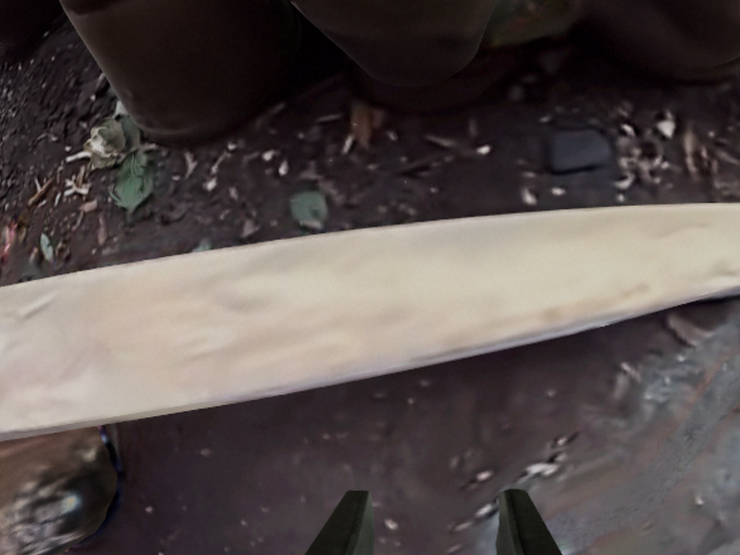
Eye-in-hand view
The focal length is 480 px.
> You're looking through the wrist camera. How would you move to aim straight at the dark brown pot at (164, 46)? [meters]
Slide 0.210 m left and 0.107 m up.
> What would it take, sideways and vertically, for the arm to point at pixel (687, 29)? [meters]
Roughly 0.206 m right and 0.122 m up.
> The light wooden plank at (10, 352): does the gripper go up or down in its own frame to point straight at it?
Shift down.
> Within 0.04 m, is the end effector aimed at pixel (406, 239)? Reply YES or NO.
YES.
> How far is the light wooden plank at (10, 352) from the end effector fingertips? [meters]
0.202 m.
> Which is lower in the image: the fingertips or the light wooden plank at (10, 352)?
The fingertips are lower in the image.
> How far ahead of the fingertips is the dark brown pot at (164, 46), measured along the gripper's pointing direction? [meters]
That'd be 0.289 m.
